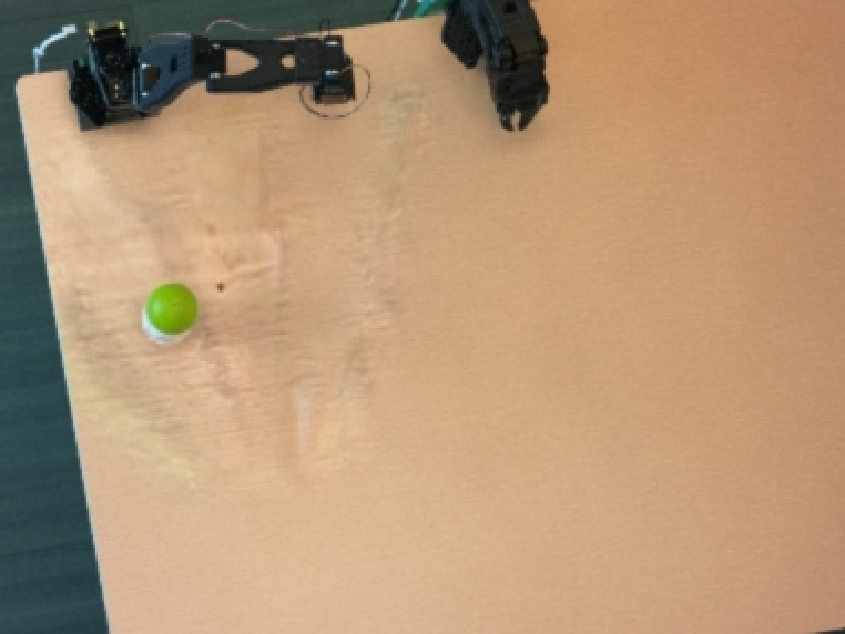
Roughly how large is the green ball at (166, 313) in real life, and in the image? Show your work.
True span ≈ 6.2 cm
Edge pixels: (153, 327), (190, 290)
Apparent span = sqrt((190 - 153)^2 + (327 - 290)^2) = 52 px
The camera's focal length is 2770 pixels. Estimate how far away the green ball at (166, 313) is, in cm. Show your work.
Distance = focal length * true span / apparent span = 2770 * 6.2 / 52 = 330.3 cm
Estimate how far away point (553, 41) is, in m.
3.466
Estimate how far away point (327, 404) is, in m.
3.366
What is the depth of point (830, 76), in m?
3.502
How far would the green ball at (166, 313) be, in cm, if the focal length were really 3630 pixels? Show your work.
Distance = focal length * true span / apparent span = 3630 * 6.2 / 52 = 432.8 cm
